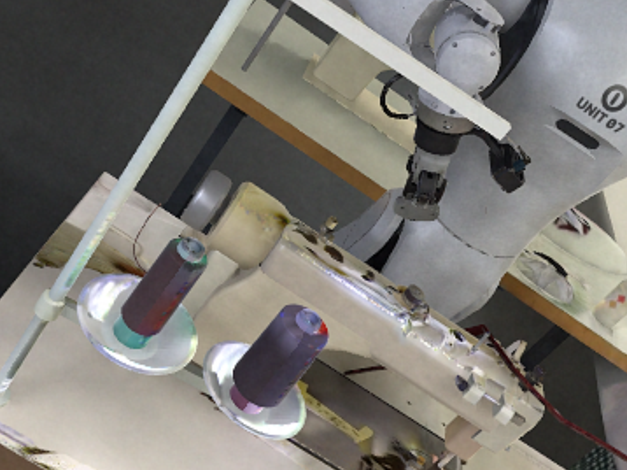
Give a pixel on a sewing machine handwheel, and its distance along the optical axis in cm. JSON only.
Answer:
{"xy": [216, 199], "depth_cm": 111.4}

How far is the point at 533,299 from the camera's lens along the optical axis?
1.98 metres

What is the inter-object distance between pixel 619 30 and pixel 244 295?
0.61 meters

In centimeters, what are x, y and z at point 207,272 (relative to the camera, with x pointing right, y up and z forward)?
(-13.7, -4.9, 115.2)

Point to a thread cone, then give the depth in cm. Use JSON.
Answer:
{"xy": [274, 346], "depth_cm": 87.2}

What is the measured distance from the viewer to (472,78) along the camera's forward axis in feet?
3.33

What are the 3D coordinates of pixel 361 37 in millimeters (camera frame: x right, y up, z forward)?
(39, 158, 713)

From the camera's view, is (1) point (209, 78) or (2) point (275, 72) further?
(2) point (275, 72)

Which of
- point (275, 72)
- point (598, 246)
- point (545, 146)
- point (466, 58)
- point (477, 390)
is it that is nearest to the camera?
point (466, 58)

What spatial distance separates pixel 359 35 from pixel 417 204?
0.47 metres

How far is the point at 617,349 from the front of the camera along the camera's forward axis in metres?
2.00

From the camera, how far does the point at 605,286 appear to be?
2.22m

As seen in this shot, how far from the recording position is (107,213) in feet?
2.70

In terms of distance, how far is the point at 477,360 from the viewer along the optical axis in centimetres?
116.4

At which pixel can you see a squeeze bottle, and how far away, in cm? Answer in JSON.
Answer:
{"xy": [608, 314], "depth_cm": 202.6}

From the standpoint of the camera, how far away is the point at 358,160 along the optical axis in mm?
1925

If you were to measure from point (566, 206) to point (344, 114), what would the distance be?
2.598 feet

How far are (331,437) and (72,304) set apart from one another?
0.48 m

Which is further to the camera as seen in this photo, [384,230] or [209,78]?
[209,78]

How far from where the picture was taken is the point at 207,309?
1151 millimetres

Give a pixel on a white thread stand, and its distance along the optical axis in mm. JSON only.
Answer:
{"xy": [156, 353], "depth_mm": 908}
